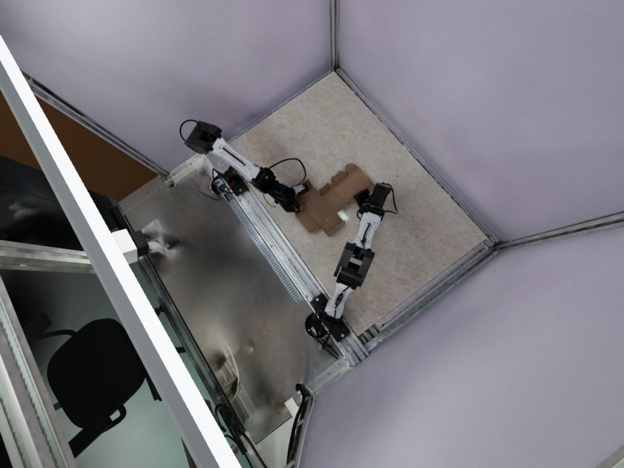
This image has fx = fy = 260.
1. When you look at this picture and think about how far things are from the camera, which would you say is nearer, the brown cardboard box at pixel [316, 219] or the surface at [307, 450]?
Between the brown cardboard box at pixel [316, 219] and the surface at [307, 450], the lens is nearest to the surface at [307, 450].
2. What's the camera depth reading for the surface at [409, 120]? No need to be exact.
From where the picture was taken, the surface at [409, 120] is about 1.17 metres away.
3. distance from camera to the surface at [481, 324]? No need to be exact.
In this image, the depth of the surface at [481, 324] is roughly 0.69 metres.
